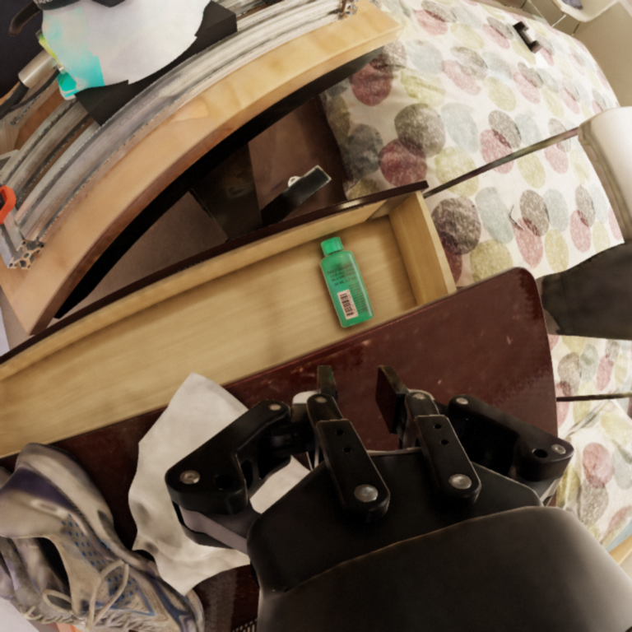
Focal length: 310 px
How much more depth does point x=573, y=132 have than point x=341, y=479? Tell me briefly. My estimate is 19.2 cm.
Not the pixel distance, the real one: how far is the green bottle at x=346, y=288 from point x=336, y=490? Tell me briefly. That's roughly 27.1 cm.
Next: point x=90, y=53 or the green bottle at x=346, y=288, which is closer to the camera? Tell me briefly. It looks like point x=90, y=53 is nearer.
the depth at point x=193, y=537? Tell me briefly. About 7.2 cm from the camera.
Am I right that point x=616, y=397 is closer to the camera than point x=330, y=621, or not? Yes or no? No
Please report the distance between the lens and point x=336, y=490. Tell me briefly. It's roughly 7.2 cm from the lens.
